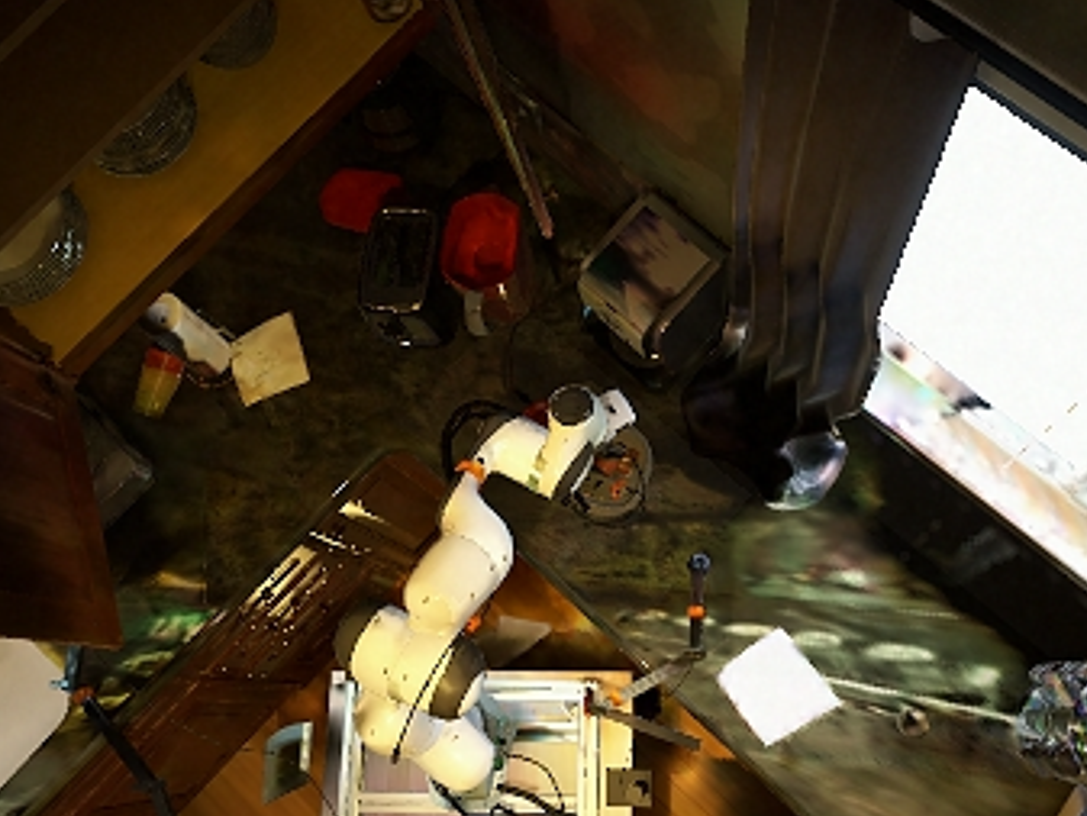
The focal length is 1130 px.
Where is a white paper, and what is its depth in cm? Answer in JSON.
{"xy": [775, 682], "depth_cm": 207.4}
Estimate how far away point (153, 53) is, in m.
1.599
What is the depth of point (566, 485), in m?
1.761
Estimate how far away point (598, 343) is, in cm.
223.0
